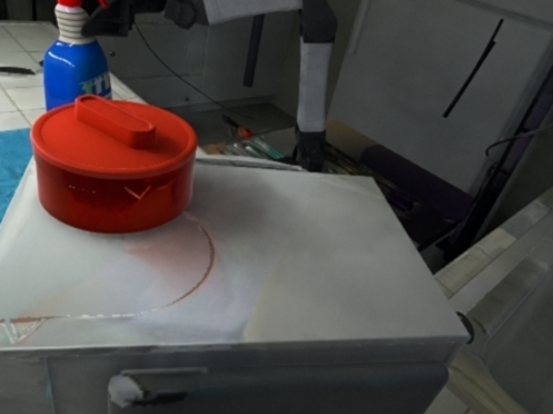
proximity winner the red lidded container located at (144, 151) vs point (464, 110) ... The red lidded container located at (144, 151)
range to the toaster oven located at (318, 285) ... 32.2 cm
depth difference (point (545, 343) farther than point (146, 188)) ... 57.6 cm
